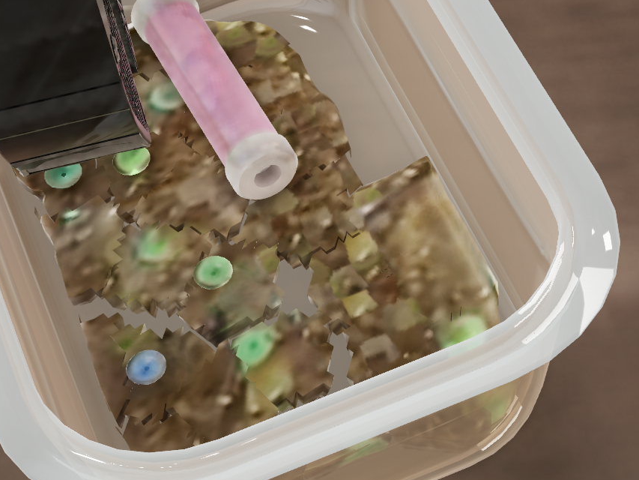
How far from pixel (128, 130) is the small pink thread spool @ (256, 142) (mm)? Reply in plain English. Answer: About 34 mm, straight-line.
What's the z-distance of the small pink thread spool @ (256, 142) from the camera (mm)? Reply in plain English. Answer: Somewhere near 403 mm.
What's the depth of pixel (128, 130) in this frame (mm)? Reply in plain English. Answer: Close to 378 mm.
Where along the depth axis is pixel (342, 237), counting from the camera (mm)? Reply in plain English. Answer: 404 mm.
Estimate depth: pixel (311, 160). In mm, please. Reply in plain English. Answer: About 417 mm from the camera.
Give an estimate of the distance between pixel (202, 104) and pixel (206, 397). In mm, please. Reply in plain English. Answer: It's about 64 mm.
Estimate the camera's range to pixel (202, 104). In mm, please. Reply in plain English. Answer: 415 mm, roughly.
